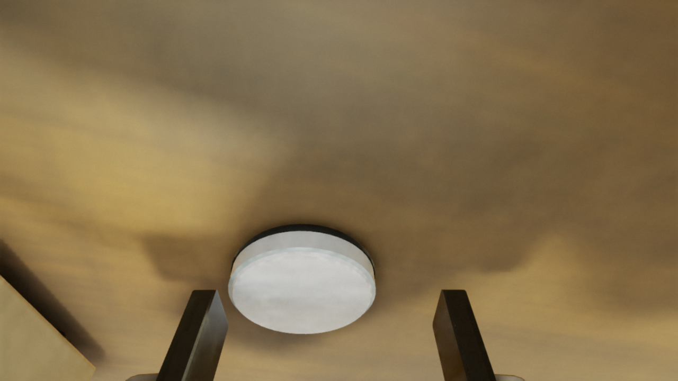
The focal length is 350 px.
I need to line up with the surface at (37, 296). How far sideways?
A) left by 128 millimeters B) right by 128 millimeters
A
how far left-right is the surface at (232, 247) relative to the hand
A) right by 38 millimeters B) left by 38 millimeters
B
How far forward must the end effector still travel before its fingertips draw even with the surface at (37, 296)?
10 millimeters
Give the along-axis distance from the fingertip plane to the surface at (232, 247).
10 millimeters
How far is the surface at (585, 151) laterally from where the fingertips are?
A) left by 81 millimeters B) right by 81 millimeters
B
